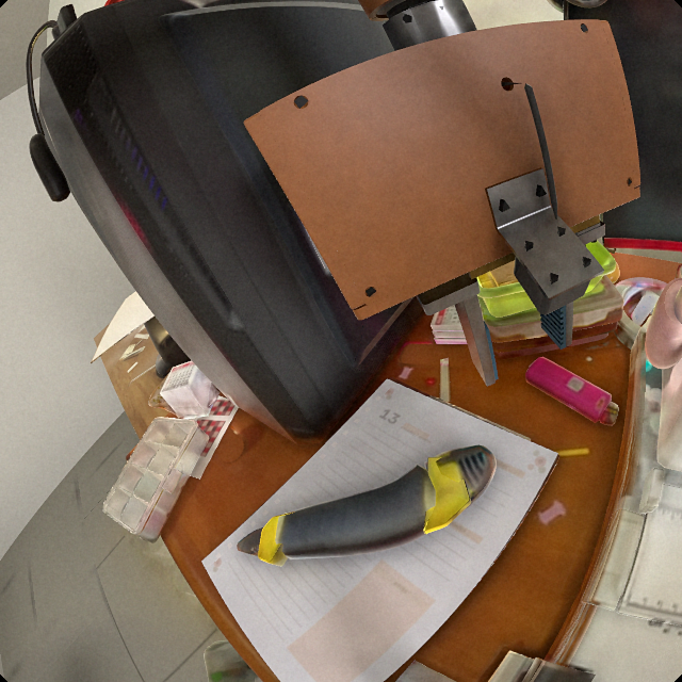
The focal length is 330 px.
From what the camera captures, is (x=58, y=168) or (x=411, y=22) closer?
(x=411, y=22)

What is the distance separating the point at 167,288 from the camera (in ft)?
0.635

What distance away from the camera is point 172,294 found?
197 mm

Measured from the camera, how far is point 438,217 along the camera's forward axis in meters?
0.109

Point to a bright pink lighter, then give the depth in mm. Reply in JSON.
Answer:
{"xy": [583, 400], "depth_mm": 184}

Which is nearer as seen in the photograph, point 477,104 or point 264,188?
point 477,104

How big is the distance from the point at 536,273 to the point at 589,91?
0.278 feet

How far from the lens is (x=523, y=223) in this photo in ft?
0.351

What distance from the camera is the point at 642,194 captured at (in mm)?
156

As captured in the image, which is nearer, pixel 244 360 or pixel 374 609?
pixel 374 609

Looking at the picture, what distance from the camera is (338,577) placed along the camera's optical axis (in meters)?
0.159

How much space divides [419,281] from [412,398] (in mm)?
140

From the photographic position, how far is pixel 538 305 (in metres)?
0.107

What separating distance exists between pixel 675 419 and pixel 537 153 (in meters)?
0.141

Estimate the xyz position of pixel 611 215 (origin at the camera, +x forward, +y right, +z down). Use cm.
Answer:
(18.4, 21.3, -9.9)

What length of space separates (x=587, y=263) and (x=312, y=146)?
0.101 metres

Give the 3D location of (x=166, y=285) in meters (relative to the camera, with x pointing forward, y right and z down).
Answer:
(0.190, -0.113, -0.036)

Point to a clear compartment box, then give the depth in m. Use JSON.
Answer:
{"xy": [150, 494], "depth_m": 0.251}

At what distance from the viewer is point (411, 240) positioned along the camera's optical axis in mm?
113
